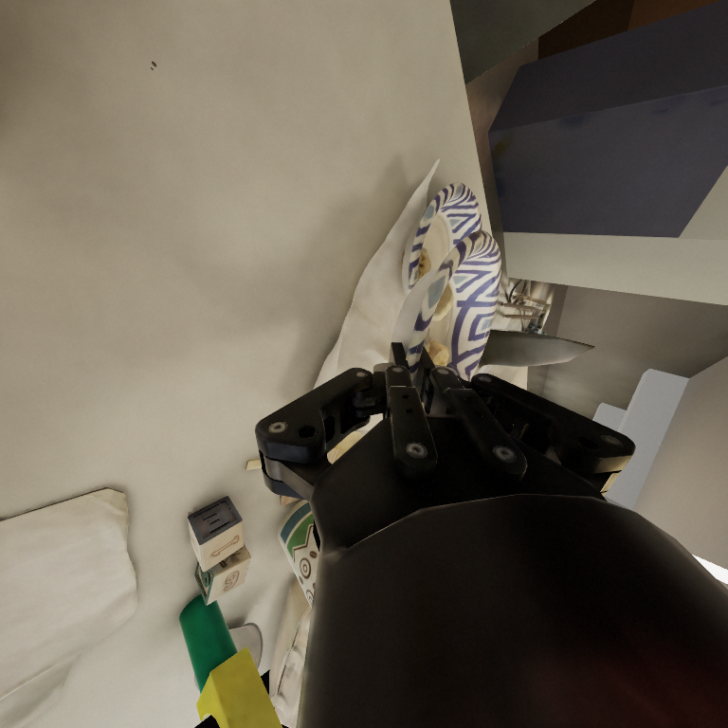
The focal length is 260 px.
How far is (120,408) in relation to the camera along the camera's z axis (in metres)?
0.146

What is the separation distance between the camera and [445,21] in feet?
0.705

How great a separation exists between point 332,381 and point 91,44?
0.162m

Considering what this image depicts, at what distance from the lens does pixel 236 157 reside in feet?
0.475

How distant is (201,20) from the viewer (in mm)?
118

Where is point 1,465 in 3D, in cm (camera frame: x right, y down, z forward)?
(-17.0, 4.8, 12.0)

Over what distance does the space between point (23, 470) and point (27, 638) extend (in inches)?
4.43

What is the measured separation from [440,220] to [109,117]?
27.8cm

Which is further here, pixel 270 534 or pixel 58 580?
pixel 270 534

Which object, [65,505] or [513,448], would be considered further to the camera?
[65,505]

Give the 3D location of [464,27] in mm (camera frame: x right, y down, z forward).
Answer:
(182, -612, 467)

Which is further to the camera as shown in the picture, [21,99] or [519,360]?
[519,360]

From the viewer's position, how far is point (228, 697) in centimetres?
17.9

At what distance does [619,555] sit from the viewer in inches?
1.27

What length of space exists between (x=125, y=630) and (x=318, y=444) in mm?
268

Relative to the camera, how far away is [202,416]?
0.593 ft

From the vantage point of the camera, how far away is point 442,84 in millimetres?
236

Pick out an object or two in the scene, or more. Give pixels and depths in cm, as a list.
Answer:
- white napkin (36, 695): 16.2 cm
- letter block (216, 518): 19.9 cm
